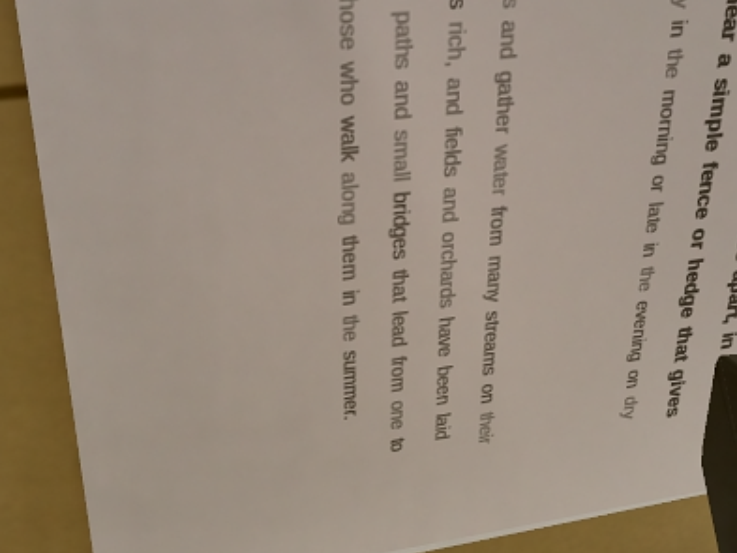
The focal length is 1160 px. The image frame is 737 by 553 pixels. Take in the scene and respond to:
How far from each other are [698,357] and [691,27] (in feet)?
0.219

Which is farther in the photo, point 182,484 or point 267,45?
point 182,484

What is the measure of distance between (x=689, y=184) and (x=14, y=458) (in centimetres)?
12.4

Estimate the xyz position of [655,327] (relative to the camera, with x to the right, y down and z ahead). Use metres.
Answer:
(0.054, 0.009, 0.216)

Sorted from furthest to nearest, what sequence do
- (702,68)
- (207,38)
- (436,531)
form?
(436,531), (702,68), (207,38)

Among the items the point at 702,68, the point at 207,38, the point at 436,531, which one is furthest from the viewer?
the point at 436,531

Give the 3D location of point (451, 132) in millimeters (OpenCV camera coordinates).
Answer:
(13, -23, 186)

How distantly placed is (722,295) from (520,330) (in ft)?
0.134

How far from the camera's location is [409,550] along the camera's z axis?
227 millimetres

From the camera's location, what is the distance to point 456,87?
0.183m

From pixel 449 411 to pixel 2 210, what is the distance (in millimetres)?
86

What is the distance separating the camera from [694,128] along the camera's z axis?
198 mm

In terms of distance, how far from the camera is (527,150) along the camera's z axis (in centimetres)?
19.1

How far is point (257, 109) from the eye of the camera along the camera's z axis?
0.176 metres

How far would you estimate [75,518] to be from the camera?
0.203 meters

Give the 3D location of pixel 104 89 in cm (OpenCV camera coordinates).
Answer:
(-3.8, -2.7, 16.8)

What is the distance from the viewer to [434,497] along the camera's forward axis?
0.221 m

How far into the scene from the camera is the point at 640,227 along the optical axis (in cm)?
20.5

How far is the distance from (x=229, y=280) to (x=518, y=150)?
2.04 inches

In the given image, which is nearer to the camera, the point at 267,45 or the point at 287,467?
the point at 267,45

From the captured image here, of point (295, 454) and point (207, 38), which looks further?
point (295, 454)

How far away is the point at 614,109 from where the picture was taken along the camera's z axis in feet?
0.630

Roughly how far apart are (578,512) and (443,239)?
0.072 m
